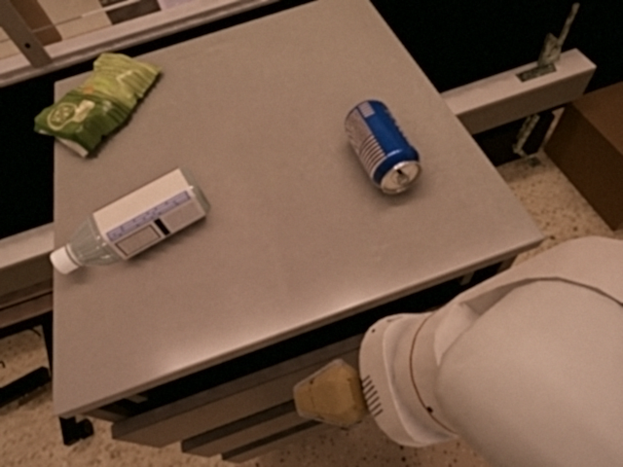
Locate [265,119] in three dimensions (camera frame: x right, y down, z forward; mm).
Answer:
(-71, -176, 655)

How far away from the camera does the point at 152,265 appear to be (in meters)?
0.544

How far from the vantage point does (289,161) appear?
60.5 cm

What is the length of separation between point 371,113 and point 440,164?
11.7 centimetres

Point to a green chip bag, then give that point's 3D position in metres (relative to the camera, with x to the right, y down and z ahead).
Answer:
[118,93], at (-0.311, -0.225, 0.686)

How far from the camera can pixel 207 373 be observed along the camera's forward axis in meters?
0.695

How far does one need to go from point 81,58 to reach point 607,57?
1.505m

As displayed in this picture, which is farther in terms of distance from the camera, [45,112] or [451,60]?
[451,60]

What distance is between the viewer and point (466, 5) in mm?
1031

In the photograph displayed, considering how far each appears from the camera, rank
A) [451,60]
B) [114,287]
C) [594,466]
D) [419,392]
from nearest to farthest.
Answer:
[594,466], [419,392], [114,287], [451,60]

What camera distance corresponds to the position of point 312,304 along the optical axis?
1.607 ft

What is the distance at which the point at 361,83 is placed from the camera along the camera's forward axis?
0.670 meters

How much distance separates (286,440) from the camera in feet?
3.294

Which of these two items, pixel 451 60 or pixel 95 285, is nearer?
pixel 95 285

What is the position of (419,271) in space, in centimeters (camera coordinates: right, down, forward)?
(12.5, 4.5, 49.4)

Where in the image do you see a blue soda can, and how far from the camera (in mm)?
[382,134], 522 mm

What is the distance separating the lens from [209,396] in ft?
1.843

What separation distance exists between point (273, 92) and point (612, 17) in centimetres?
113.6

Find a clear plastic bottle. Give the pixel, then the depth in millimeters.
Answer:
[158, 218], 521 millimeters

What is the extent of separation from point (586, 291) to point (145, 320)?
1.501ft
